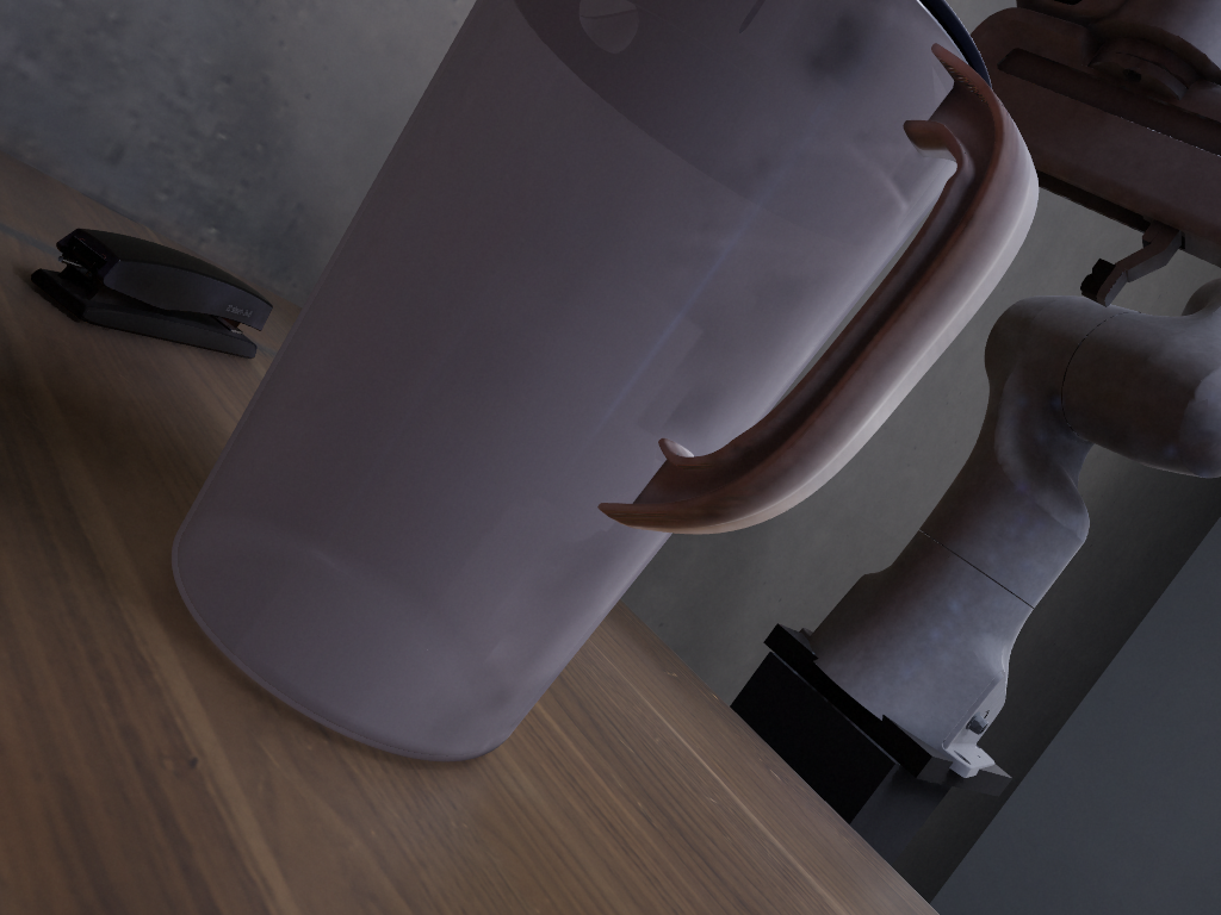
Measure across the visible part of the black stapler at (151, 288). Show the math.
Physical size ≈ 5.1 cm
Endpoints: (140, 334), (162, 245)
Size in pixels = √((162 − 140)² + (334 − 245)²) = 92 px
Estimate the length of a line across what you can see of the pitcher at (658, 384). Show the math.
Physical size ≈ 15.8 cm
Endpoints: (356, 213), (828, 480)
Size in pixels = √((828 − 356)² + (480 − 213)²) = 542 px
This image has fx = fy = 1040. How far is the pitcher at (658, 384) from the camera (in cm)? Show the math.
Depth = focal length × physical size ÷ size in pixels = 1040 × 15.8 ÷ 542 = 30.3 cm
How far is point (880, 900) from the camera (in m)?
0.480
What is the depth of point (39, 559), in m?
0.296
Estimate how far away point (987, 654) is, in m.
0.819
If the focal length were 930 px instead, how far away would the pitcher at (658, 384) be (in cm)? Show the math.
Depth = focal length × physical size ÷ size in pixels = 930 × 15.8 ÷ 542 = 27.1 cm
